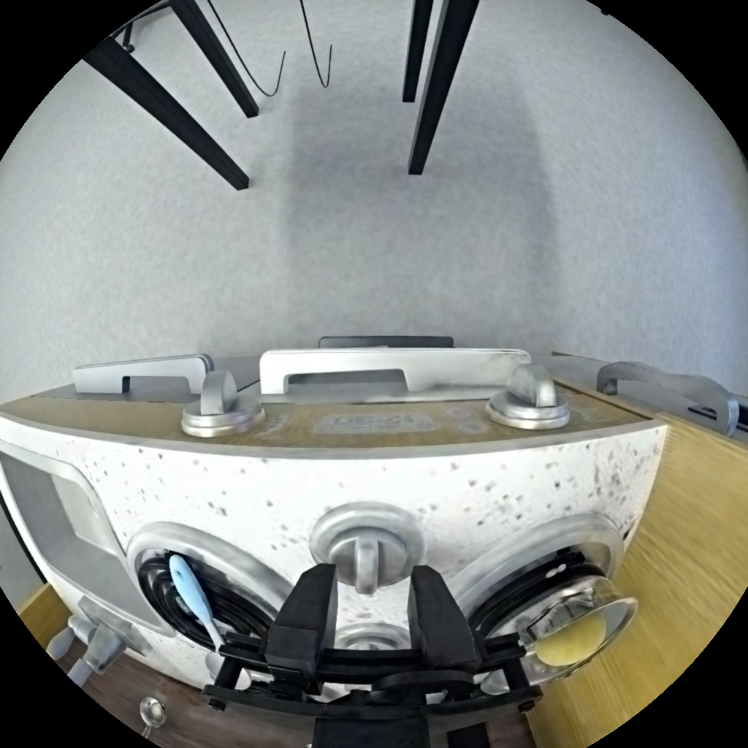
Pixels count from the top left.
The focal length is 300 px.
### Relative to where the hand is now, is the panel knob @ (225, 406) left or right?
The panel knob @ (225, 406)? left.

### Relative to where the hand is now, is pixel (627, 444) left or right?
Pixel (627, 444)? right.

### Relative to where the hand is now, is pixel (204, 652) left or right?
Pixel (204, 652)? left.

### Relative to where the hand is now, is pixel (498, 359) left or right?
Pixel (498, 359)? right.

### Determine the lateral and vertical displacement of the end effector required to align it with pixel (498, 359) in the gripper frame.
The gripper should go 11 cm to the right and 8 cm up.

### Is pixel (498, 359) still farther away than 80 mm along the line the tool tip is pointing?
Yes.

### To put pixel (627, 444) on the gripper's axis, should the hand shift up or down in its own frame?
In the end effector's frame, pointing straight at pixel (627, 444) requires the gripper to move up.

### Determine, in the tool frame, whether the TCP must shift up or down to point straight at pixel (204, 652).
Move the gripper down.

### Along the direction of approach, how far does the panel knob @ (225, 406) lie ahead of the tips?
Roughly 5 cm.

